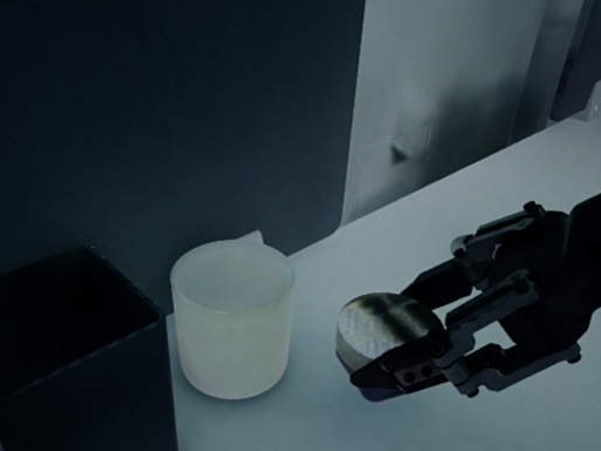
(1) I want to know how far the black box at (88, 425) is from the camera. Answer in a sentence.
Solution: The range from the camera to the black box at (88, 425) is 261 mm.
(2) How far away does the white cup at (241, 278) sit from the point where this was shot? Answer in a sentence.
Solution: The depth of the white cup at (241, 278) is 409 mm.
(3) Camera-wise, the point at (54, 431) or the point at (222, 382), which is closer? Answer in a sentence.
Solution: Checking the point at (54, 431) against the point at (222, 382), the one with less depth is the point at (54, 431).
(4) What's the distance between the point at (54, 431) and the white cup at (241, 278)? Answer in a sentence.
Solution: A straight line from the point at (54, 431) to the white cup at (241, 278) would be 183 mm long.
